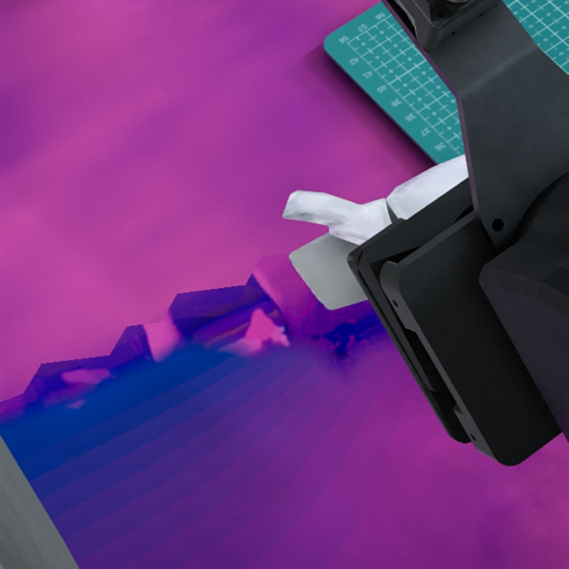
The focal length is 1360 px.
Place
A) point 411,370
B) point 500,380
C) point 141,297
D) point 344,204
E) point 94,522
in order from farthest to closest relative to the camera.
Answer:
point 141,297 > point 94,522 > point 344,204 > point 411,370 > point 500,380

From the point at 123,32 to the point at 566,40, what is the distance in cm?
20.0

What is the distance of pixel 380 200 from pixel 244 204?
0.118 metres

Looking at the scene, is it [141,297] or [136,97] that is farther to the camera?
[136,97]

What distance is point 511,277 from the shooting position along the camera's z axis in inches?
12.59

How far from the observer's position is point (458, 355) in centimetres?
35.8

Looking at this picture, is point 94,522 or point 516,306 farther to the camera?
point 94,522

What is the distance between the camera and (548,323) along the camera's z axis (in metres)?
0.310

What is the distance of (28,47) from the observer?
2.072ft

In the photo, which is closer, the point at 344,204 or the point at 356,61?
the point at 344,204

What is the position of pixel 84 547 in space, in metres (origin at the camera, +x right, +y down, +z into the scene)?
(-0.074, 0.098, 0.507)

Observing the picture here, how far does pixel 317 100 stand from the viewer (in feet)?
1.940

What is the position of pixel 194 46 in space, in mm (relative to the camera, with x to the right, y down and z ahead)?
(-41, -107, 617)

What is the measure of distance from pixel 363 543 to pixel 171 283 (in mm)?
137

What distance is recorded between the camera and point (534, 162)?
1.161 feet

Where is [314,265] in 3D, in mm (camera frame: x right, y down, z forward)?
(10, -7, 464)

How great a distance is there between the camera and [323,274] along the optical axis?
1.516 feet

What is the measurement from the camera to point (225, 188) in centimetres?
57.6

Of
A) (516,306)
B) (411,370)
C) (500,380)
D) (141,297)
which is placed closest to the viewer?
(516,306)

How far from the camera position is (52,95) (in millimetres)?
615

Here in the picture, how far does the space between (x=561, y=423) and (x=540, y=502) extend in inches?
6.02

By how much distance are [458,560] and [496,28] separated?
21.2 centimetres

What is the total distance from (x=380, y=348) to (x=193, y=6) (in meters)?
0.199
